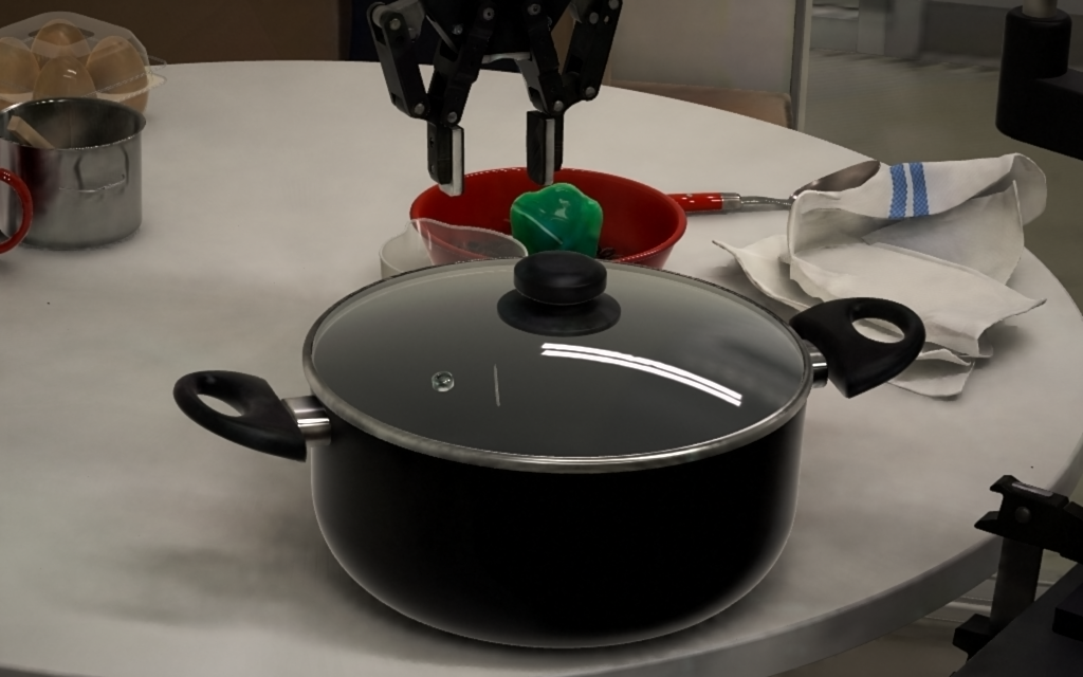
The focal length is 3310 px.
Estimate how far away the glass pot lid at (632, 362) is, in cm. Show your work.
Real size ≈ 24.8 cm
Edge pixels: (302, 362), (811, 362)
Size in the image = 811 - 302 = 509 px
Distance = focal length × real size / size in the image = 3310 × 24.8 / 509 = 161.3 cm
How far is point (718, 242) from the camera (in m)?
1.982
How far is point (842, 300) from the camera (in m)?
1.700
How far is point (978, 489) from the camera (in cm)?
175.3
